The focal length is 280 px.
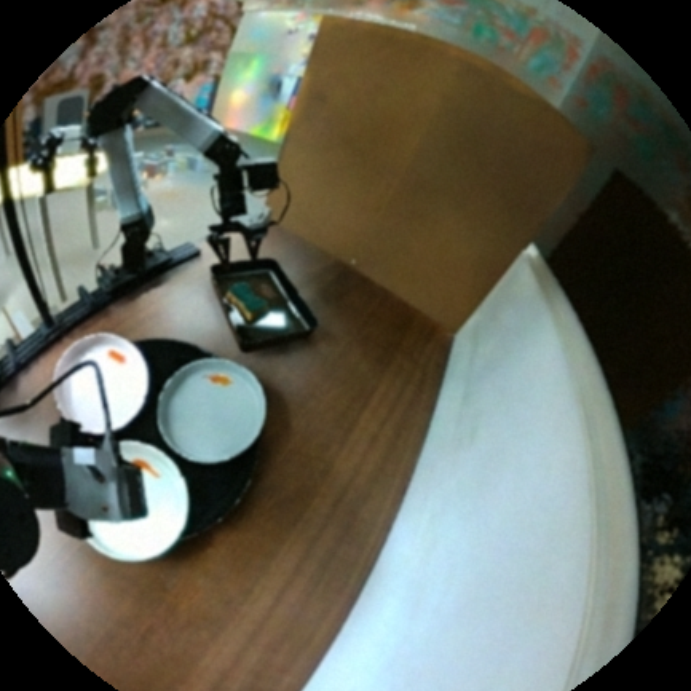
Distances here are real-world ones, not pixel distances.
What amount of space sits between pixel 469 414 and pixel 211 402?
443 millimetres

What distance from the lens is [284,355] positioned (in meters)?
0.580

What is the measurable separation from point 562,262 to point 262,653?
34.36 inches

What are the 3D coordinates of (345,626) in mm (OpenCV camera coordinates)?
(0, 417, 271)

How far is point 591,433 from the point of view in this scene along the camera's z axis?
18.2 centimetres

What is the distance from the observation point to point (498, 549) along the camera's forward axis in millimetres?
187

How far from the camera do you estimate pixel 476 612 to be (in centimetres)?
14.6

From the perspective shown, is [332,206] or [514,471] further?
[332,206]

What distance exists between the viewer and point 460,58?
39.3 cm

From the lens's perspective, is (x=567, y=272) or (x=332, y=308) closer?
(x=567, y=272)

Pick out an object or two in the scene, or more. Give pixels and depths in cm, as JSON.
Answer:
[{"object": "black rectangular tray", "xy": [299, 316], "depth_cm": 65.5}, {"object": "light grey plate", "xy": [208, 402], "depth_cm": 43.0}]

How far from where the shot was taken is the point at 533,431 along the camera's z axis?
25.9 centimetres

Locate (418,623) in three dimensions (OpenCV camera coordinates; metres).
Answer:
(0.077, 0.289, 0.185)

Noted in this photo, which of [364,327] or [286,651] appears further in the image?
[364,327]

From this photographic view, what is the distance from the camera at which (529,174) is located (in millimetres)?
517

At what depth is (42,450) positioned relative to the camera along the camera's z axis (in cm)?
11.7

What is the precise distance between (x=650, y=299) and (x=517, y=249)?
525 millimetres

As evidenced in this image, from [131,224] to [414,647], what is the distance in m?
0.781
